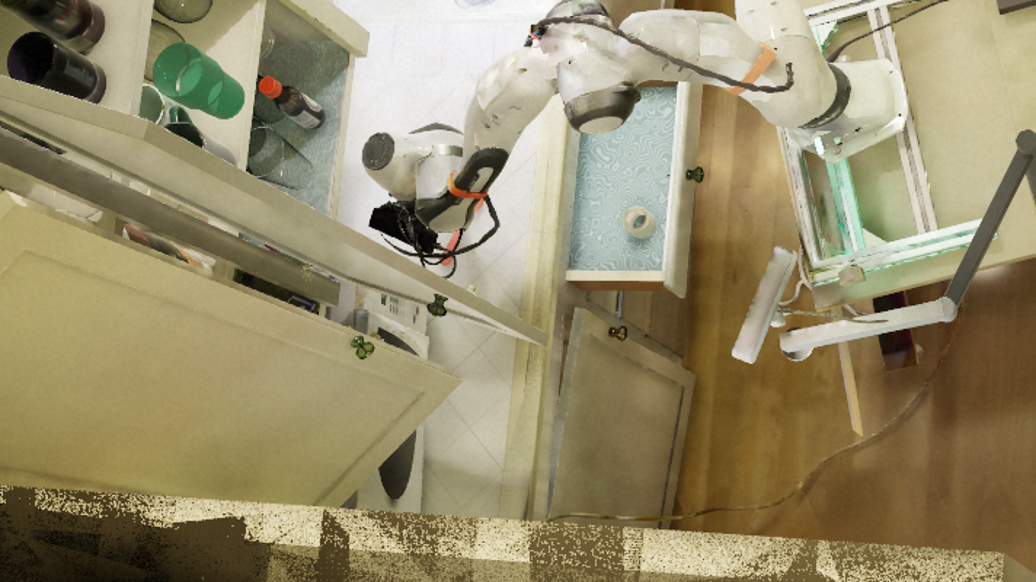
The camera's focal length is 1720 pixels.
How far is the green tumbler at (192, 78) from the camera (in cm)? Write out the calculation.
Real span ~ 15.1 cm
Endpoints: (157, 58), (242, 107)
Apparent span = sqrt((242 - 157)**2 + (107 - 58)**2) = 98 px
Depth = focal length * real span / apparent span = 1720 * 15.1 / 98 = 265.0 cm
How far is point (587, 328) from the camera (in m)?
3.340
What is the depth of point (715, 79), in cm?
271.7
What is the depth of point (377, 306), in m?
3.060
